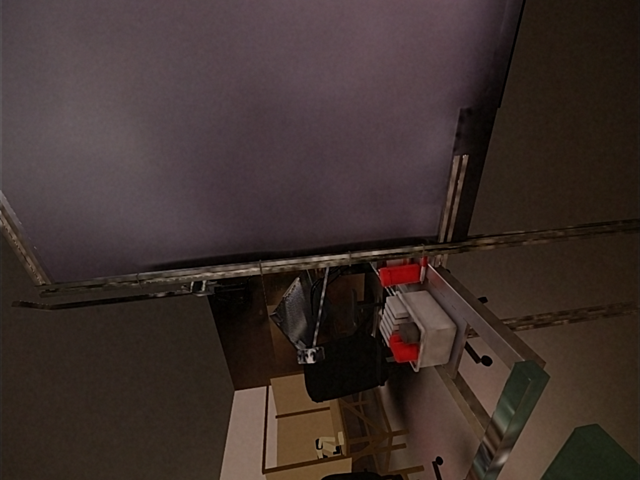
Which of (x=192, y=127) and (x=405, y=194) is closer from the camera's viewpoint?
(x=192, y=127)

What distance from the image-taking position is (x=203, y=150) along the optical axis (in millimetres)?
468

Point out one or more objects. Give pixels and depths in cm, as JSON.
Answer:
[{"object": "red container", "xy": [393, 278], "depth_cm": 70.2}]

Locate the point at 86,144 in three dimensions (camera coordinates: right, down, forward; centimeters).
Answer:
(-40.0, -16.4, 43.9)

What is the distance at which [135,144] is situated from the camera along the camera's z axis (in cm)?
45.0

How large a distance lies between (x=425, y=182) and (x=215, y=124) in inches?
17.01

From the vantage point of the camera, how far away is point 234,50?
411 millimetres

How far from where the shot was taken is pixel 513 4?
1.429ft

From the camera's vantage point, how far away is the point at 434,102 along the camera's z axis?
19.11 inches

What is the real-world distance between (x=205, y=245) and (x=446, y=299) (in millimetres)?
559

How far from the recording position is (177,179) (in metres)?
0.484

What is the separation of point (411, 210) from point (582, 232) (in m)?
0.479

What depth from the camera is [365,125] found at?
19.19 inches

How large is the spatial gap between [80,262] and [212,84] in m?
0.449

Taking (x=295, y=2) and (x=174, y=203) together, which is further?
(x=174, y=203)

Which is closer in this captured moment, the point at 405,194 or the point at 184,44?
the point at 184,44

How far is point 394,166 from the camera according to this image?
52.9 centimetres

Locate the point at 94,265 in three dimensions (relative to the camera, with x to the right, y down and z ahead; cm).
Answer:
(-47.0, 5.4, 53.5)
